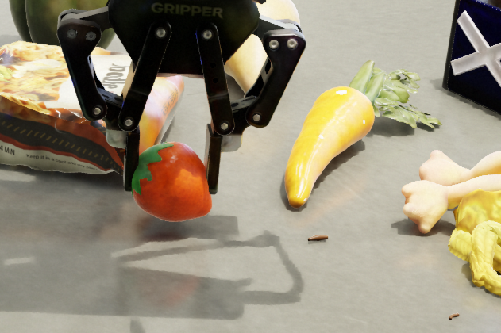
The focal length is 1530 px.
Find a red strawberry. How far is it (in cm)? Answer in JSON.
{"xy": [179, 185], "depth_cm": 85.8}
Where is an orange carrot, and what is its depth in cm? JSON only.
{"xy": [335, 122], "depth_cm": 97.5}
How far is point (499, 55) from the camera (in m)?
1.078
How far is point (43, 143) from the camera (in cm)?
94.1
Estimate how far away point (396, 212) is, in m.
0.928
